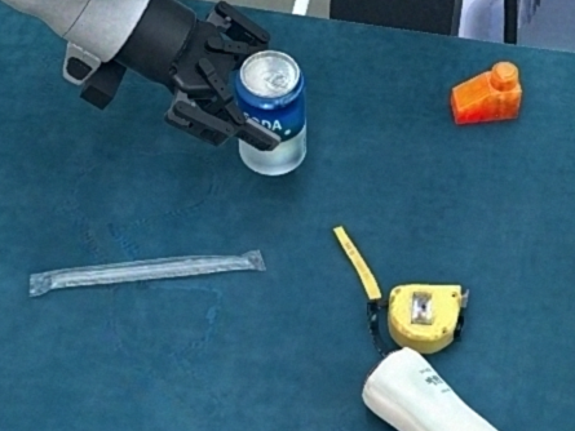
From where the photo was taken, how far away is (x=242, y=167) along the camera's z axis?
70.48 inches

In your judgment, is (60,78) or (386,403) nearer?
(386,403)

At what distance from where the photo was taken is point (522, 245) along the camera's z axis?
5.705 feet

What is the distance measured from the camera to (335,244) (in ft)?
5.698

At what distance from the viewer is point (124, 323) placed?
1.681 metres

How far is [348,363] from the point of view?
165.9 cm

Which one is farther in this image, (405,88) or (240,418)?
(405,88)

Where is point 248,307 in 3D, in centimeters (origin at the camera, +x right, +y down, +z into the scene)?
(-3.6, 8.6, 169.3)

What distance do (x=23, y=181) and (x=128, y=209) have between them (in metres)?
0.109

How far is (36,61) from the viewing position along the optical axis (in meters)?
1.868

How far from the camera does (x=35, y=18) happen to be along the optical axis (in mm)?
1902

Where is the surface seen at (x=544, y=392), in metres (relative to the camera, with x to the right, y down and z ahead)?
(0.230, 0.159, 1.644)

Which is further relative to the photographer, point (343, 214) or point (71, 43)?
point (343, 214)

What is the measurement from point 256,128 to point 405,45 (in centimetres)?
30.0

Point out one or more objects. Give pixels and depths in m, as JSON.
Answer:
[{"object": "blue drink can", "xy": [268, 83], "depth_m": 1.636}, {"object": "yellow tape measure", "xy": [415, 324], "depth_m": 1.647}, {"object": "thin translucent strip", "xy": [114, 270], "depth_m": 1.700}]

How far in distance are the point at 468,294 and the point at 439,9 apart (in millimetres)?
463

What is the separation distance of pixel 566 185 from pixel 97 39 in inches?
19.30

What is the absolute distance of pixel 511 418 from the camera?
5.341 feet
